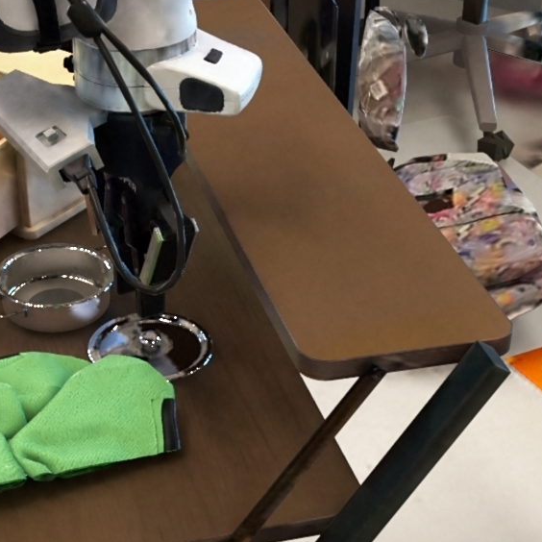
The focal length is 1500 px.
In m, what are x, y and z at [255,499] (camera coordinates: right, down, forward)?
(-0.011, 0.157, 1.034)

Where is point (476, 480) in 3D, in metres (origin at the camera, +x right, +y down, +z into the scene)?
(0.295, 0.303, 2.183)

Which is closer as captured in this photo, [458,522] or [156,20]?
[156,20]

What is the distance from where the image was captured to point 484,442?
7.422ft

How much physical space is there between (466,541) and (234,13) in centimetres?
92.4

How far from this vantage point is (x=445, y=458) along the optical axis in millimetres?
2226

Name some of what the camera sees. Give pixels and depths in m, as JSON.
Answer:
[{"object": "green cloth", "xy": [74, 399], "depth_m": 1.059}, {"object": "silver pot", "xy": [57, 292], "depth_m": 1.253}]

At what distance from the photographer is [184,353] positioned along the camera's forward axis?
1.178m

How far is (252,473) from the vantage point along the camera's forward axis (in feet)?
3.470

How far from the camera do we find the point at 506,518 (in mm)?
2113

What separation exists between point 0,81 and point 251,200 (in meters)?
0.206

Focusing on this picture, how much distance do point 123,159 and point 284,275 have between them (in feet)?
0.464

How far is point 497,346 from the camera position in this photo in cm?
98.4

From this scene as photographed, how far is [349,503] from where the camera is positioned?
1011mm

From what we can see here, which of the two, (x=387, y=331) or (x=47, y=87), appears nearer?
(x=387, y=331)

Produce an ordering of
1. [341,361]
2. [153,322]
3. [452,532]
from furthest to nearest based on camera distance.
1. [452,532]
2. [153,322]
3. [341,361]

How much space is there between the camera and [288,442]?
42.85 inches

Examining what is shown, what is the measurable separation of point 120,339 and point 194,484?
0.612 feet
